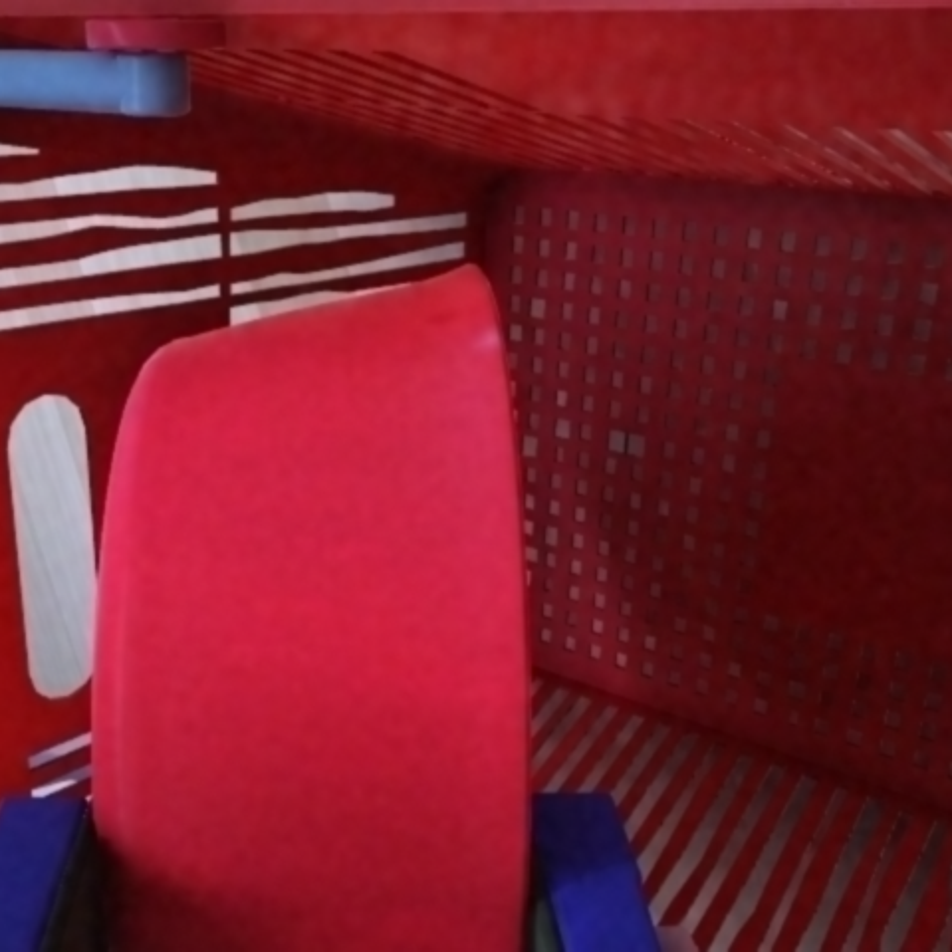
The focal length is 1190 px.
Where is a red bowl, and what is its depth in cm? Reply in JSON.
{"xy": [338, 586], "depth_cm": 12.5}
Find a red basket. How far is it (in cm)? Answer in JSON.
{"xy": [917, 498], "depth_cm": 23.9}
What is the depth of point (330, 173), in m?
0.245
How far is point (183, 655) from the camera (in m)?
0.127
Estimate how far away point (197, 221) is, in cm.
34.3
